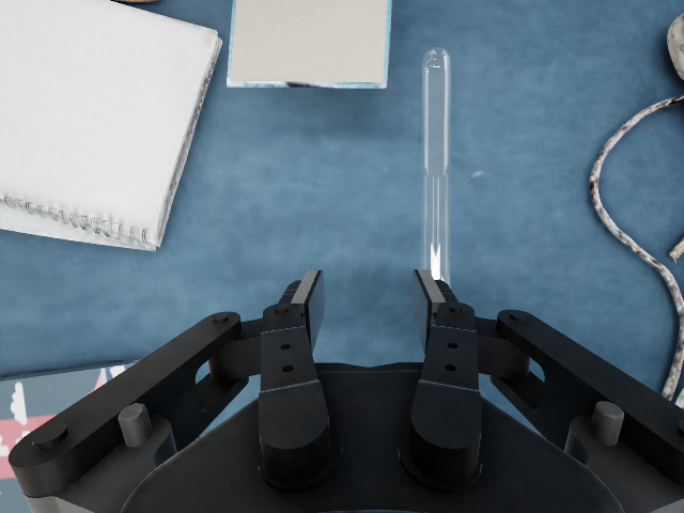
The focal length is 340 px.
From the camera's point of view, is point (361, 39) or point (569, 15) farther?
point (569, 15)

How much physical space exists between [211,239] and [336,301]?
99 mm

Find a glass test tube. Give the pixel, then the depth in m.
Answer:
[441, 206], 0.214 m

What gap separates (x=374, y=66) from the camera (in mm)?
149

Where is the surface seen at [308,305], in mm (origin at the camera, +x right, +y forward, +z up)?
(-12, 122, -17)

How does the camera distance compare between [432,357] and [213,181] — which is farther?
[213,181]

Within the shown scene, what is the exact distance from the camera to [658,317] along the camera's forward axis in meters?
0.22

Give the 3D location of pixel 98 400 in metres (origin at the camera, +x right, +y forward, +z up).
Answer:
(-0.053, 0.078, -0.032)

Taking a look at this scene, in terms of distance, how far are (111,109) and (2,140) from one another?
0.246 feet

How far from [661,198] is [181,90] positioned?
13.38 inches

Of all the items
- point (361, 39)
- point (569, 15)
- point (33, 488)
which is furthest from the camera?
point (569, 15)

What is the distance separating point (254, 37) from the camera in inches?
5.98

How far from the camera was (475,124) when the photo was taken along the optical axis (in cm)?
23.1

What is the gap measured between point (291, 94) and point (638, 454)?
0.25 m

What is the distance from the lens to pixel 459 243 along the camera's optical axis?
0.23 metres

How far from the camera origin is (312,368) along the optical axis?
0.08 m

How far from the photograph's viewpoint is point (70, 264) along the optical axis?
0.830 ft

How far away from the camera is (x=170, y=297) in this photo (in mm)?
247
